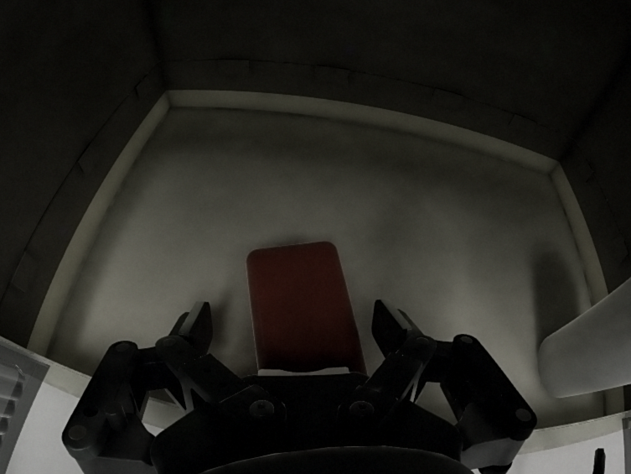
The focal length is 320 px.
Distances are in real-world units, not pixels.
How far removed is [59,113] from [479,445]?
10.23 inches

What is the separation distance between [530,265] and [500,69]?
0.176 meters

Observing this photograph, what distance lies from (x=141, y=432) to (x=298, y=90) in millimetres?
292

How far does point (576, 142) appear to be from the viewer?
0.867ft

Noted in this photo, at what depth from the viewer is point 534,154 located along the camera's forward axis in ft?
0.985

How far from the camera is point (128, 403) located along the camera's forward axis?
0.274ft

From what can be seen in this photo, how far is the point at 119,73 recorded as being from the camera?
0.650 feet

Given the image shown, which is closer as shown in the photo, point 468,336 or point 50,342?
point 468,336

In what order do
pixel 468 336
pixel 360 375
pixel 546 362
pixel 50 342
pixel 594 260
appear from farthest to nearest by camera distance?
pixel 594 260 > pixel 546 362 > pixel 50 342 > pixel 468 336 > pixel 360 375

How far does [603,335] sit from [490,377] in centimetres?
11.9

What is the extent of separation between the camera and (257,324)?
0.155 meters

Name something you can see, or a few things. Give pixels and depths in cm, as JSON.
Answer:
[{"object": "cup", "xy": [607, 351], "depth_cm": 12.4}]

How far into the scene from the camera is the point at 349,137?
0.295 metres

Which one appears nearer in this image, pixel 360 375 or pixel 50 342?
pixel 360 375

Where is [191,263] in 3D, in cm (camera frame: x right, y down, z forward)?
(-8.5, 1.7, 20.6)

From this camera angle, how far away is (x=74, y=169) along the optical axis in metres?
0.172

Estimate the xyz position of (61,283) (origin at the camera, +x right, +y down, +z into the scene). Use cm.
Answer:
(-17.6, 3.0, 17.1)

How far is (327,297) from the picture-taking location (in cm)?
16.5
